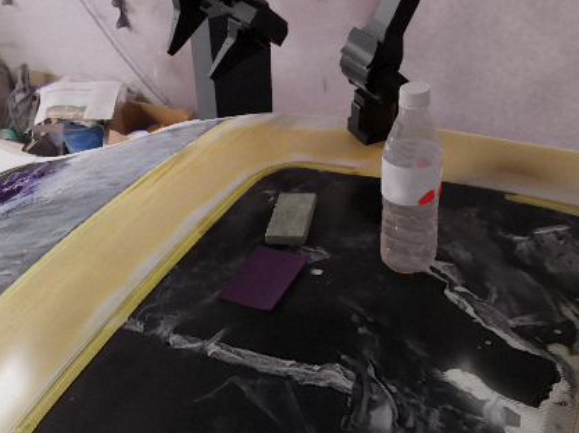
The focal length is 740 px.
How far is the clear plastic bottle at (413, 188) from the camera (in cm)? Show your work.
Physical size ≈ 6.3 cm
Endpoints: (381, 188), (441, 189)
Size in pixels = √((441 − 381)² + (189 − 188)²) = 60 px
Depth = focal length × physical size ÷ size in pixels = 740 × 6.3 ÷ 60 = 77.7 cm
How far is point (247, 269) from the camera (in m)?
0.93
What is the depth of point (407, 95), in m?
0.75
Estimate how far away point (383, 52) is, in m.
1.04
